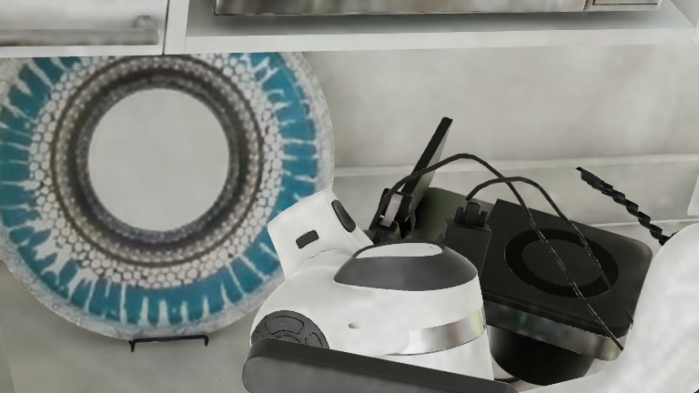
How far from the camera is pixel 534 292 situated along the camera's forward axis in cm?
171.6

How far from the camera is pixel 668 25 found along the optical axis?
6.069 feet

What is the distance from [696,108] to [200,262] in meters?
0.747

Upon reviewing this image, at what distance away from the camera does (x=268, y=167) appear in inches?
84.16

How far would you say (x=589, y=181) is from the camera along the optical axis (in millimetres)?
1497

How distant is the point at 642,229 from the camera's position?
2.471 m

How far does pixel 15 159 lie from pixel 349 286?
779 mm

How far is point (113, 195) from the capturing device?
2.084 m

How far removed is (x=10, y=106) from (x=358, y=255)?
2.486 ft

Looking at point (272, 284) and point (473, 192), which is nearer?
point (473, 192)

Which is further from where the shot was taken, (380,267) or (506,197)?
(506,197)

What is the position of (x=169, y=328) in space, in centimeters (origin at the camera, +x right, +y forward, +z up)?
(-21.5, 211.1, -15.8)

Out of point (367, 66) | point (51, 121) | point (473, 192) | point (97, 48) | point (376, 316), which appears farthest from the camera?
point (367, 66)

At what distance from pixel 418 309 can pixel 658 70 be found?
1.112 meters

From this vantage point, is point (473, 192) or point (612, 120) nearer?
point (473, 192)

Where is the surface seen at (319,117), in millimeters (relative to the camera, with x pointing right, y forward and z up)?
(-37, 2146, 96)

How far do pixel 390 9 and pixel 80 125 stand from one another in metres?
0.489

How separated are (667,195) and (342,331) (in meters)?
1.219

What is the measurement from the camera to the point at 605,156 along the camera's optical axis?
7.951ft

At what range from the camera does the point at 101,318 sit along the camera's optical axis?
6.838ft

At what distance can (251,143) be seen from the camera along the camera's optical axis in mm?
2129

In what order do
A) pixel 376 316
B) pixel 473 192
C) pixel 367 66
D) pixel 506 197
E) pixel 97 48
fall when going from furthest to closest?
1. pixel 506 197
2. pixel 367 66
3. pixel 97 48
4. pixel 473 192
5. pixel 376 316

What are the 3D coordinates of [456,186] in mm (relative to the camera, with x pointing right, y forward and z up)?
(142, 2352, 13)
